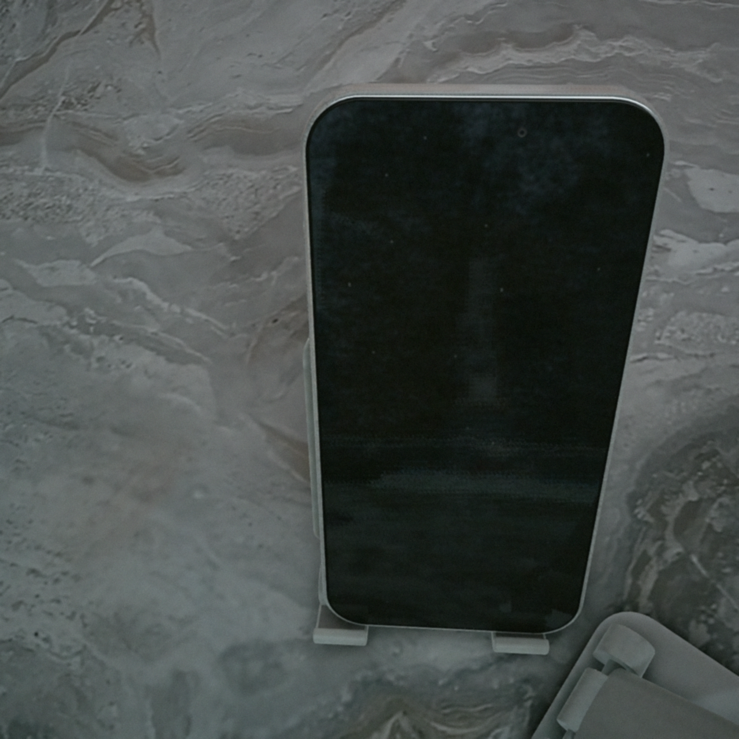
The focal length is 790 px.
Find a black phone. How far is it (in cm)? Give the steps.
Location: (463, 238)
Endpoints: (310, 357), (629, 360)
Span in the image = √((629 − 310)² + (360 − 357)²) = 319 px
Actual span ≈ 7.1 cm
Distance = focal length × actual span ÷ span in the image = 790 × 7.1 ÷ 319 = 17.6 cm
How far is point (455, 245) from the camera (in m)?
0.163
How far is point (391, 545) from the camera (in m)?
0.208
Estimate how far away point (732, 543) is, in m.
0.241
